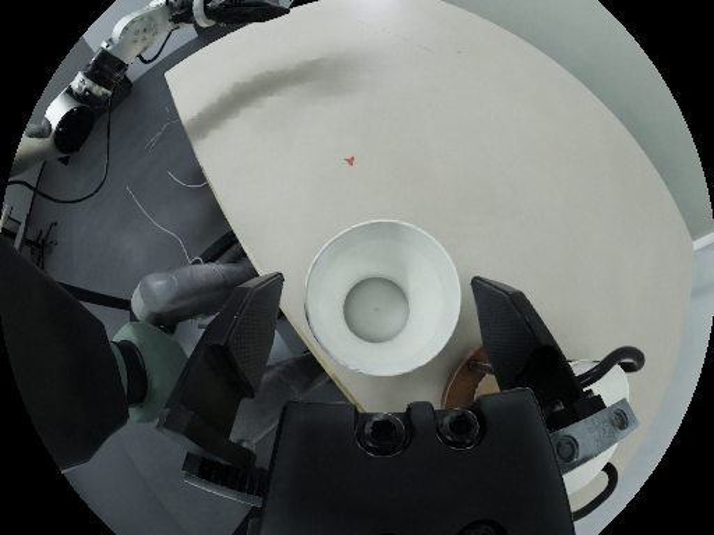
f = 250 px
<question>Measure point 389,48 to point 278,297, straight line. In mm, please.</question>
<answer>427</answer>
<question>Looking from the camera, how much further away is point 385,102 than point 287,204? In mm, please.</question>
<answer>33</answer>
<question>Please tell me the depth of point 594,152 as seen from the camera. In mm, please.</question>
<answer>234</answer>
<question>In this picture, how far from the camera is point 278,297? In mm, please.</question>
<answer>98</answer>
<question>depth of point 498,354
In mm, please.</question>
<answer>75</answer>
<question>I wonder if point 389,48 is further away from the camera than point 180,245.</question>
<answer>No</answer>
